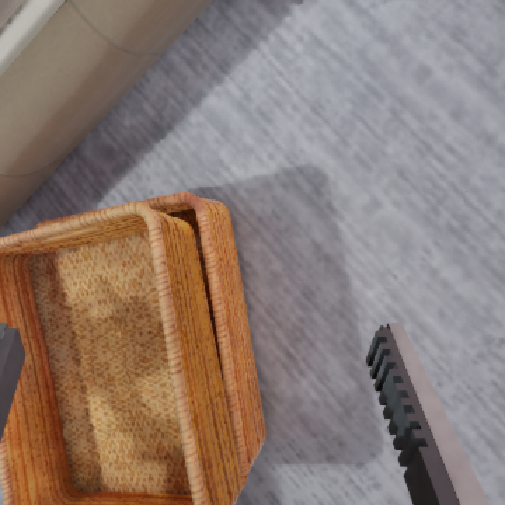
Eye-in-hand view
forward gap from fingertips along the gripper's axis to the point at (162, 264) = 337 millimeters
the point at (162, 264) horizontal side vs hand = left
